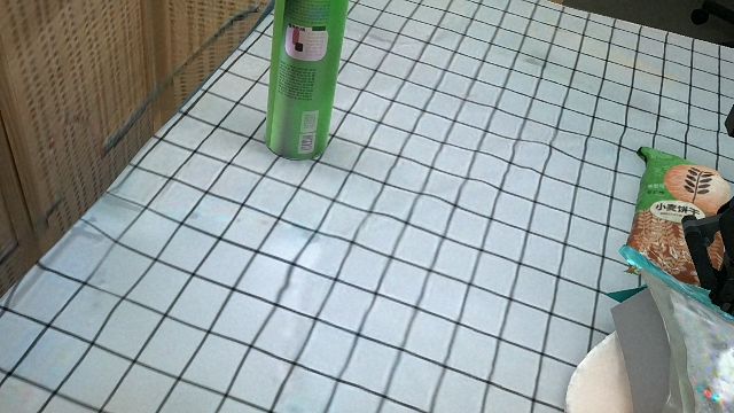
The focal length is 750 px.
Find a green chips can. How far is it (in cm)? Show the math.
Position in the image: (293, 126)
Opposite edges: (269, 76), (337, 81)
Span in the image = √((337 - 269)² + (81 - 76)²) = 68 px
True span ≈ 6.6 cm
Depth = focal length · true span / span in the image = 750 · 6.6 / 68 = 72.8 cm
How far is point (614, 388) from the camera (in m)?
0.62
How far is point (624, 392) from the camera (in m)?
0.62
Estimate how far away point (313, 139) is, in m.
0.77
